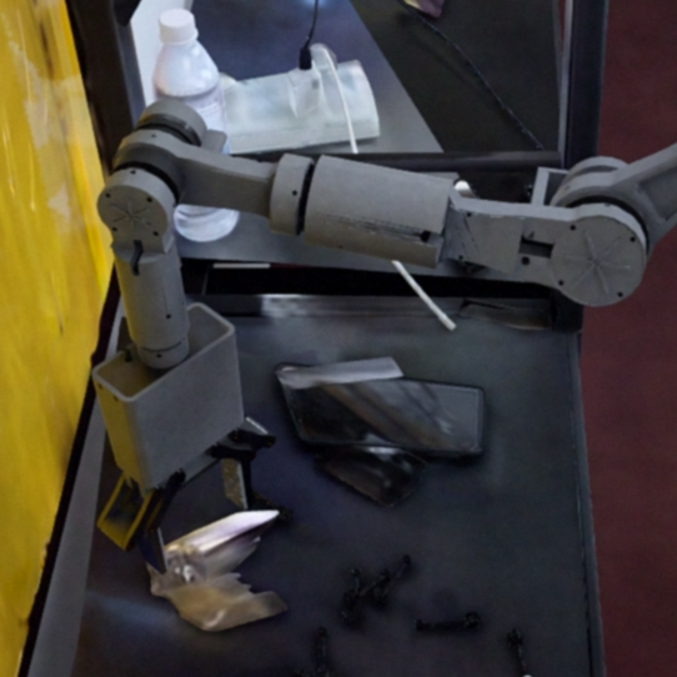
Using depth, how far is the crumpled wrapper @ <216, 595> from the phone @ <447, 410>?
(A) 26 centimetres (B) 15 centimetres
=> A
Measure longest side of the phone @ <447, 410>.
(A) 17 centimetres (B) 9 centimetres (C) 6 centimetres (D) 12 centimetres
=> A
Work out how far the phone @ <447, 410> is from the camera's viewpoint.
(A) 413 centimetres (B) 71 centimetres (C) 128 centimetres (D) 230 centimetres
=> C
What distance separates the crumpled wrapper from the camera?
(A) 57 centimetres (B) 115 centimetres
=> B
